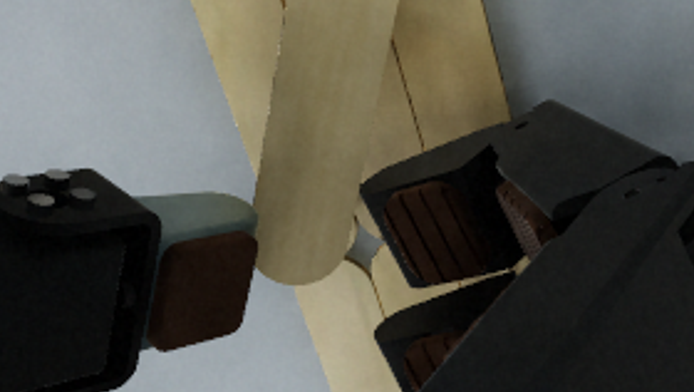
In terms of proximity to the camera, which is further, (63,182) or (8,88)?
(8,88)

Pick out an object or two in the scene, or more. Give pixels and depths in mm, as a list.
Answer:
- cut wooden popsicle stick (325, 152): 200 mm

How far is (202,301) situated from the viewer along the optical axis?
0.192m

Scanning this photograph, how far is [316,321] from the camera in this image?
252mm

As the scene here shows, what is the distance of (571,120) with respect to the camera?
0.597ft

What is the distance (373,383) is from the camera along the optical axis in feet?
0.843

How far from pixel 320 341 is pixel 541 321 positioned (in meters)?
0.130

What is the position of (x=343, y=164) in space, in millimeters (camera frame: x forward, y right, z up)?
(202, -1, 5)

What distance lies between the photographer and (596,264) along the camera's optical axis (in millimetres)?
134

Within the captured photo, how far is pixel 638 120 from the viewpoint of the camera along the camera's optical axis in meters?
0.214

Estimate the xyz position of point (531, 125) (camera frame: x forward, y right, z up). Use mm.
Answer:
(189, 29, 11)

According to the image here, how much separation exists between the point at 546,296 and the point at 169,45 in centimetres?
11.9

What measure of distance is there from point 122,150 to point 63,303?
7.6 cm

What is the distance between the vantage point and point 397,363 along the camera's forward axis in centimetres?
20.9

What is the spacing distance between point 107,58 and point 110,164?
0.025m

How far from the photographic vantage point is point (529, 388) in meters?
0.118
